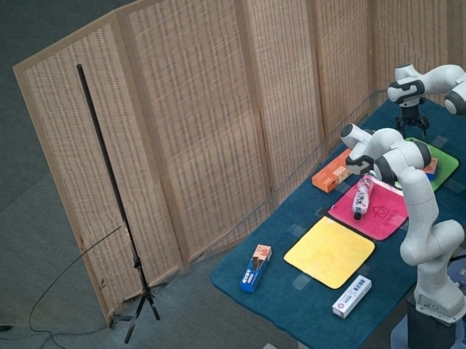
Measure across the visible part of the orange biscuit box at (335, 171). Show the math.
Real size ≈ 9.8 cm
Edges: (329, 163), (342, 180)
Apparent size = √((342 - 329)² + (180 - 163)²) = 21 px
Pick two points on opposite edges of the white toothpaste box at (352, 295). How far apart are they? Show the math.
Real size ≈ 19.7 cm
Edges: (336, 314), (367, 278)
Apparent size = √((367 - 336)² + (314 - 278)²) = 48 px
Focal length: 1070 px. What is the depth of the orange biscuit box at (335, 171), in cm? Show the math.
Distance from the camera = focal length · real size / apparent size = 1070 · 9.8 / 21 = 499.3 cm
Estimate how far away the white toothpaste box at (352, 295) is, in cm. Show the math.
Distance from the camera = focal length · real size / apparent size = 1070 · 19.7 / 48 = 439.1 cm
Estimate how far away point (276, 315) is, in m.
4.290
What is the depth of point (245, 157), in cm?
506.3
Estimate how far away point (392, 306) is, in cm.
425.1
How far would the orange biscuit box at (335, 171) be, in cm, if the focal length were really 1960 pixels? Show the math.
Distance from the camera = focal length · real size / apparent size = 1960 · 9.8 / 21 = 914.7 cm
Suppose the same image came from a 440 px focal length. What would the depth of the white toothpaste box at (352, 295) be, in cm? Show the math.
Distance from the camera = focal length · real size / apparent size = 440 · 19.7 / 48 = 180.6 cm
